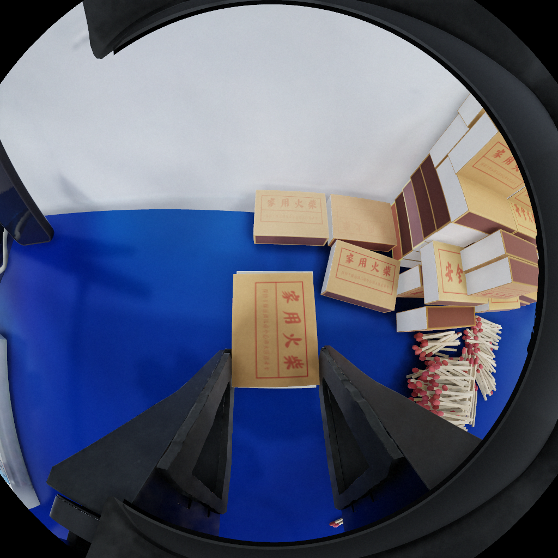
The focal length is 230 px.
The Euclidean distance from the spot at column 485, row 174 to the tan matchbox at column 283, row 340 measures 13.2 centimetres.
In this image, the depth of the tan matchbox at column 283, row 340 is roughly 9.5 centimetres.
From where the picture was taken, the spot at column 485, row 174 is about 7.9 centimetres away.
